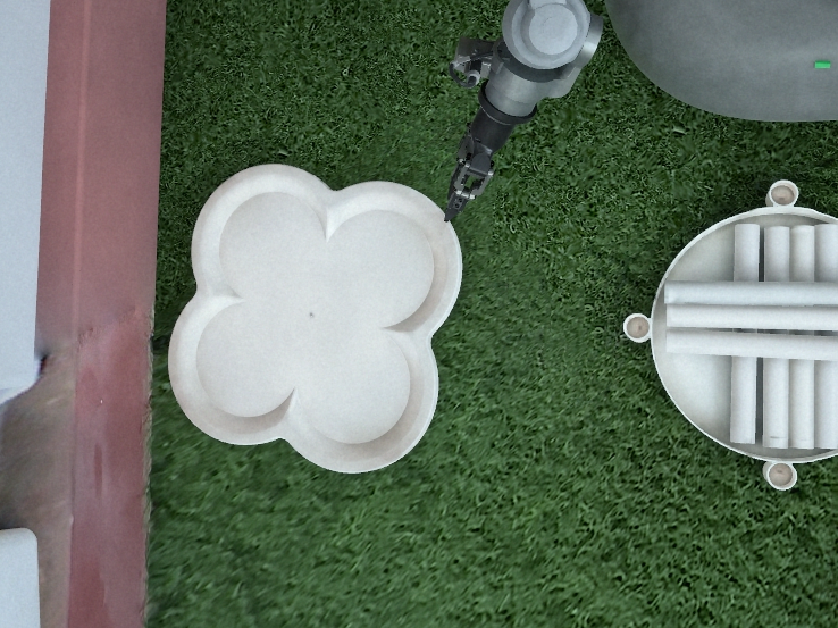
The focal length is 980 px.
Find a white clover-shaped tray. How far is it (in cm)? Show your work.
Pixel: (370, 283)
Edge pixels: (289, 442), (339, 189)
Apparent size = √((339 − 289)² + (442 − 189)²) = 258 px
Actual size ≈ 37.0 cm
Depth = focal length × actual size ÷ apparent size = 980 × 37.0 ÷ 258 = 140.5 cm
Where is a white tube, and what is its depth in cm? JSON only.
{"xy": [744, 411], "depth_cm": 122.8}
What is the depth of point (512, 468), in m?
1.335
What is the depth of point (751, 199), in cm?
128.6
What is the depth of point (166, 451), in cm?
149.1
